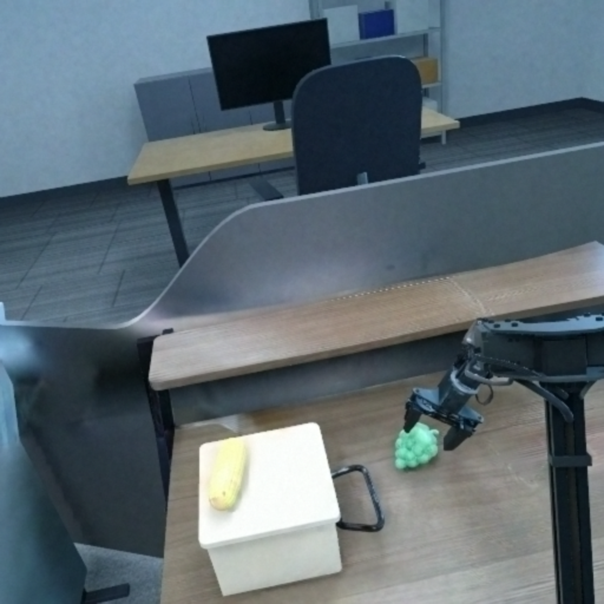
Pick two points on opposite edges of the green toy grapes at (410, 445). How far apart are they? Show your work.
Actual span ≈ 5.8 cm
Opposite edges: (395, 445), (436, 445)
Span in pixels = 436 - 395 = 41 px
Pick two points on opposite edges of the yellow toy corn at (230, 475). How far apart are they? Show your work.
Actual span ≈ 3.2 cm
Opposite edges: (213, 470), (241, 478)
Span in pixels = √((241 - 213)² + (478 - 470)²) = 29 px
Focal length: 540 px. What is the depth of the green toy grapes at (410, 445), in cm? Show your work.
Distance from the camera = focal length × actual span / span in pixels = 540 × 5.8 / 41 = 76.4 cm
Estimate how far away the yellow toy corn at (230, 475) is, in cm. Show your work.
Distance from the camera = focal length × actual span / span in pixels = 540 × 3.2 / 29 = 59.6 cm
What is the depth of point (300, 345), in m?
0.82
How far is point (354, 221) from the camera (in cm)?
90.4
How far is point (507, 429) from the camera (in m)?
0.78
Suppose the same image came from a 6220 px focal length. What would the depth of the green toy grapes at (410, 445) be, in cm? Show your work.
Distance from the camera = focal length × actual span / span in pixels = 6220 × 5.8 / 41 = 879.9 cm
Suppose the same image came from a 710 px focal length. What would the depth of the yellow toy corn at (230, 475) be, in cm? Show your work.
Distance from the camera = focal length × actual span / span in pixels = 710 × 3.2 / 29 = 78.3 cm
